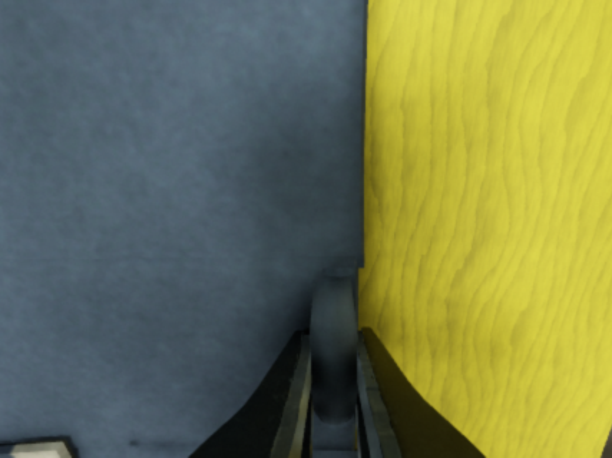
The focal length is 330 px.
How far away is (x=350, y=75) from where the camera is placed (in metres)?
0.08

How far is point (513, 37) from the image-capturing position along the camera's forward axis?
7.5 centimetres

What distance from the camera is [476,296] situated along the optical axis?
96 millimetres

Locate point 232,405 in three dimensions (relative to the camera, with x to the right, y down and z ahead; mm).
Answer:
(-23, 57, 107)

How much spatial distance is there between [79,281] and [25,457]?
0.07 metres

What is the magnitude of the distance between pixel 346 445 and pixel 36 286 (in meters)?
0.11

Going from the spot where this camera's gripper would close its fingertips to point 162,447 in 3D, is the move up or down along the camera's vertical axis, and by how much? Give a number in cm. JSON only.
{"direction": "down", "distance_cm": 3.9}

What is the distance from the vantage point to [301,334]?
9.2 centimetres

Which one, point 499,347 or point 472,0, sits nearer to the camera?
point 472,0

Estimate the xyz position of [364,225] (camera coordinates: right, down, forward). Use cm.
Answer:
(1.7, -0.1, 9.1)

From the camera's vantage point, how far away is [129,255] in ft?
0.31

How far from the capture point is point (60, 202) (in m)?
0.09

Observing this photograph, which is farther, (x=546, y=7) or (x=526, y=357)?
(x=526, y=357)

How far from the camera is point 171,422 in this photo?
0.11m

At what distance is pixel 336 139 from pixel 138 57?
0.161ft

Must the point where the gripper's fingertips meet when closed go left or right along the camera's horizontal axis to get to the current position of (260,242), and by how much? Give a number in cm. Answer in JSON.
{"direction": "left", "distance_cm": 2.1}

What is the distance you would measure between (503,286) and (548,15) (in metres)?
0.07

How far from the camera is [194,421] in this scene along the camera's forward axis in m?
0.11

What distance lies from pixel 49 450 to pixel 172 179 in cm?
10.2

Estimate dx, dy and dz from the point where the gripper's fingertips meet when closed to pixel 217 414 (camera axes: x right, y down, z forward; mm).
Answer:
(-37, 26, 12)

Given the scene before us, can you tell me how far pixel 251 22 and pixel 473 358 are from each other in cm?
11.3

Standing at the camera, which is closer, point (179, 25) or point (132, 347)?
point (179, 25)

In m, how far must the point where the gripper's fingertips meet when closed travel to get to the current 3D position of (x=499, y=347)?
0.05

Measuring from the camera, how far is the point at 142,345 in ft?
0.34

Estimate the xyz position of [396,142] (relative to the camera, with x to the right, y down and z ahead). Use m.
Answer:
(0.023, -0.022, 0.084)
